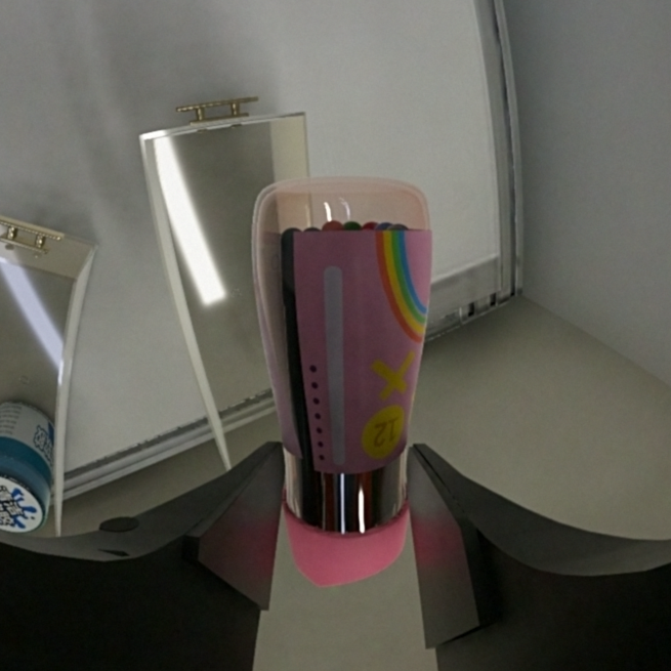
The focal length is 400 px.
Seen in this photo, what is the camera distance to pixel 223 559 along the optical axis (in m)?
0.063

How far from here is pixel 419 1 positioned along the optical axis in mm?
212

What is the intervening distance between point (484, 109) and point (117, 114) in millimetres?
270

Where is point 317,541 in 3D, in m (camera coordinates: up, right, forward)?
(-0.063, -0.006, 0.110)

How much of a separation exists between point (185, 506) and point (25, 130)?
0.242 meters

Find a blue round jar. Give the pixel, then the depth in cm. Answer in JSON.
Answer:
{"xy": [7, 437], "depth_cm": 19.8}

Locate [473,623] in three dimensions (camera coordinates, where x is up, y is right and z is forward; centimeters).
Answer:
(-4.4, 2.0, 4.6)

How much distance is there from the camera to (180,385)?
0.940 feet

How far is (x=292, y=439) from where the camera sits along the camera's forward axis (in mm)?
107

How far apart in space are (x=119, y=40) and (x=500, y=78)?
0.997 feet

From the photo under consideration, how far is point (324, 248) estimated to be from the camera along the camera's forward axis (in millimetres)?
83

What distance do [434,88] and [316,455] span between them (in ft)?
0.897

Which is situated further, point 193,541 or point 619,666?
point 193,541

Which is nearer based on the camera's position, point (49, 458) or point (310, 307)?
point (310, 307)

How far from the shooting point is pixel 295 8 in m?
0.192

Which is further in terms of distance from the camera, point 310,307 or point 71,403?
point 71,403

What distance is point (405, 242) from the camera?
0.086m

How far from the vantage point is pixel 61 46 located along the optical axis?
15.0 centimetres
